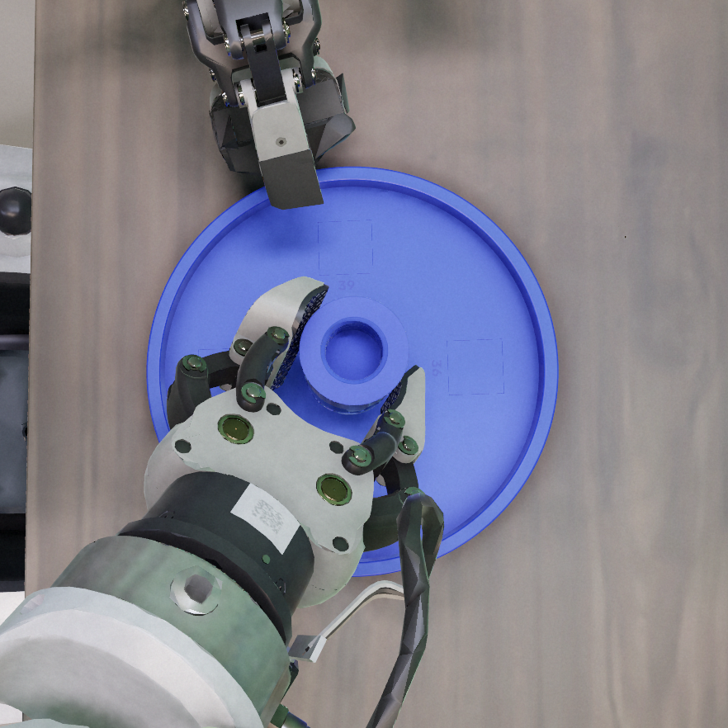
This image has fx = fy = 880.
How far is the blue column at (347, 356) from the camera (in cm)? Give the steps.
Physical span ≈ 4.4 cm
Edge pixels: (313, 391), (393, 312)
Span in the image = √((393 − 313)² + (391 − 312)²) = 112 px
Depth = focal length × physical span / span in the image = 880 × 4.4 / 112 = 34.6 cm
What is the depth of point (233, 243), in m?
0.449
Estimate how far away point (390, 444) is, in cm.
31.2
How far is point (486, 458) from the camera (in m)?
0.436
